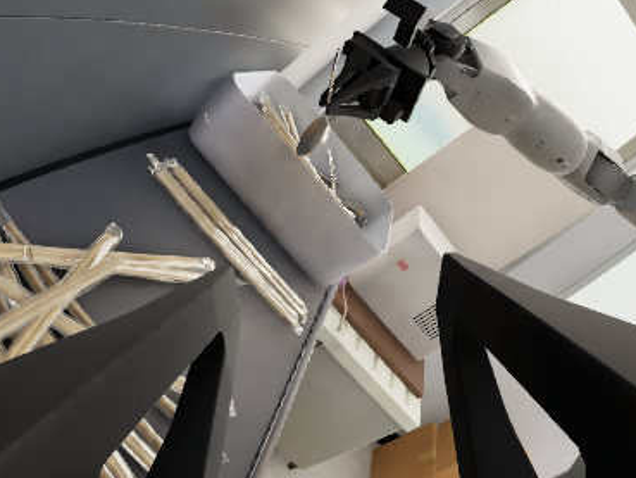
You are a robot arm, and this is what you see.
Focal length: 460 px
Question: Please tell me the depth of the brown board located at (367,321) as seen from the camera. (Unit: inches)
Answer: It's 56 inches away.

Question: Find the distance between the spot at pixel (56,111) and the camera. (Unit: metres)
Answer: Depth: 0.30 metres.

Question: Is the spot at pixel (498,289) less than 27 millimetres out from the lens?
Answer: No.

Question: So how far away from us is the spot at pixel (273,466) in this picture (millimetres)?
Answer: I'd estimate 1477 millimetres.

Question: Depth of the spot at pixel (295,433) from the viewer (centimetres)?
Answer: It's roughly 144 centimetres from the lens.

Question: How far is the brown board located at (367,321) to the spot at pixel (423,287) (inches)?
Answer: About 8 inches apart.

